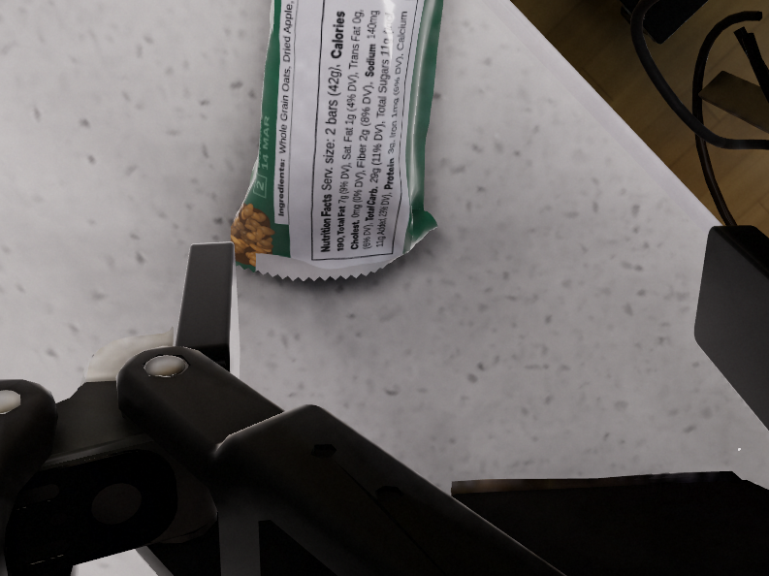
Camera frame vertical offset sign from the tool axis for the spot at pixel (564, 443) = down
the spot at pixel (310, 311) separation from fingertips = 107 mm
the spot at pixel (564, 443) forward offset from fingertips along the approach axis = 91 mm
fingertip distance (the spot at pixel (271, 202)) = 77 mm
lateral correction for the spot at pixel (564, 443) = right
